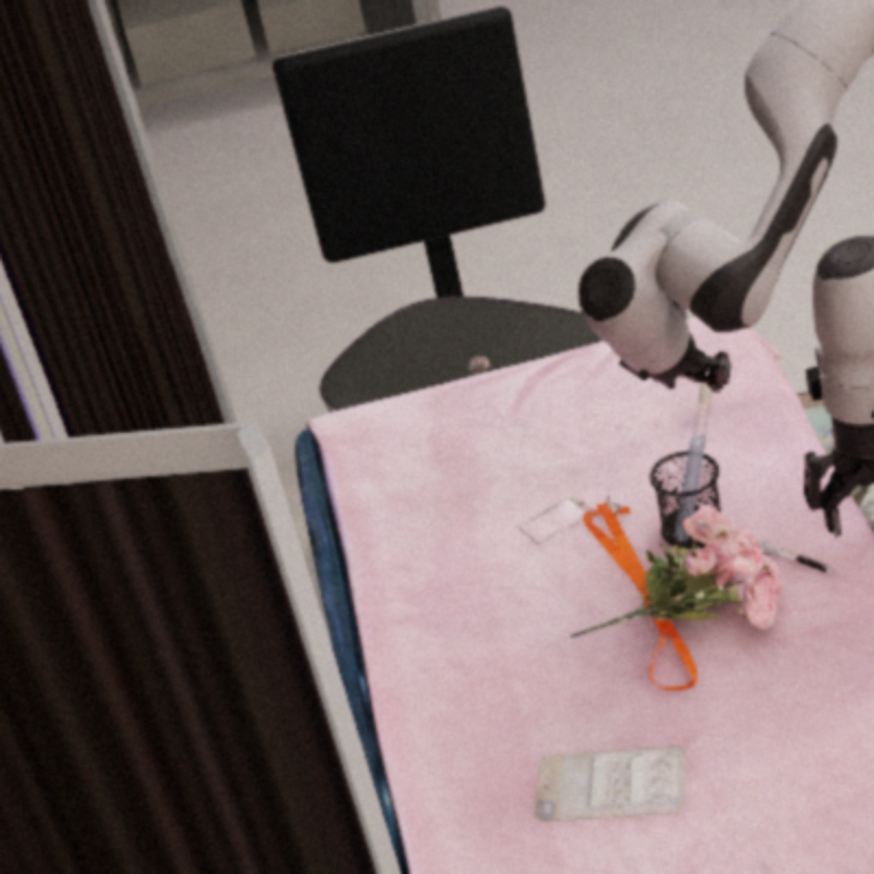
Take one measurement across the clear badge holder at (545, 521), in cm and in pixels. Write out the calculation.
Real size: about 9.4 cm
Opposite edges: (526, 535), (585, 504)
Size in pixels = sqrt((585 - 526)^2 + (535 - 504)^2) = 67 px
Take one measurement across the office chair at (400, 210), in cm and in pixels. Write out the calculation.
Real size: about 41.7 cm
Opposite edges: (317, 231), (541, 175)
Size in pixels = sqrt((541 - 317)^2 + (231 - 175)^2) = 231 px
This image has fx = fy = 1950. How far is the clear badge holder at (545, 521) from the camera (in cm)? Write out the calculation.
Depth = focal length * real size / size in pixels = 1950 * 9.4 / 67 = 273.6 cm
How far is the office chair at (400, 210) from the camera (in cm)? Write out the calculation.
Depth = focal length * real size / size in pixels = 1950 * 41.7 / 231 = 352.0 cm
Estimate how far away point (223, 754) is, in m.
1.28
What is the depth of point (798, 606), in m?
2.44
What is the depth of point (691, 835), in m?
2.17
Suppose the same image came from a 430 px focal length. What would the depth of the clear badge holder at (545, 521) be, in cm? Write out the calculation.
Depth = focal length * real size / size in pixels = 430 * 9.4 / 67 = 60.3 cm
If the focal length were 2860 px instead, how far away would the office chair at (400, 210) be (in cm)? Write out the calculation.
Depth = focal length * real size / size in pixels = 2860 * 41.7 / 231 = 516.3 cm
